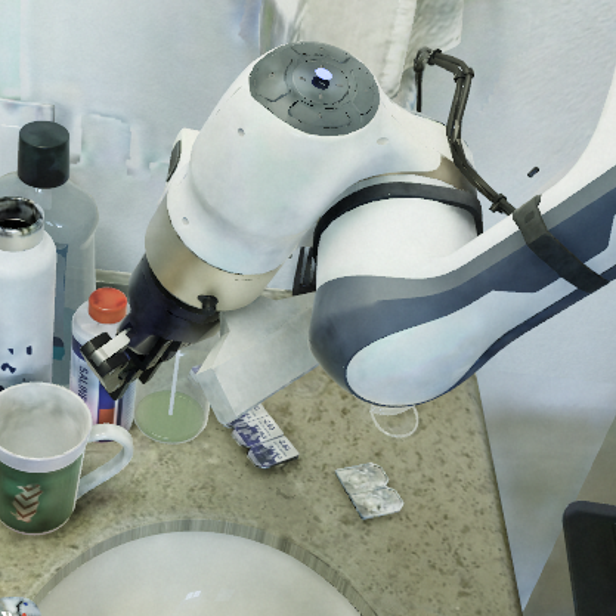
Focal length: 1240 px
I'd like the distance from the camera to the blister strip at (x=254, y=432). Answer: Approx. 1190 mm.
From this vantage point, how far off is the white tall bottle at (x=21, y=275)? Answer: Approx. 996 mm.
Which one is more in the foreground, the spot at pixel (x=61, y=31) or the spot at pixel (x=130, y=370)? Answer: The spot at pixel (x=130, y=370).
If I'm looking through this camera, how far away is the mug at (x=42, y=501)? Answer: Approx. 1026 mm.
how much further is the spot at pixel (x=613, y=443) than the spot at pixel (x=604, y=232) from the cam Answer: Approx. 871 mm.
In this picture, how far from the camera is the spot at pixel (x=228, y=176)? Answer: Approx. 702 mm.
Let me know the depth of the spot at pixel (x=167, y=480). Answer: Approx. 1138 mm.
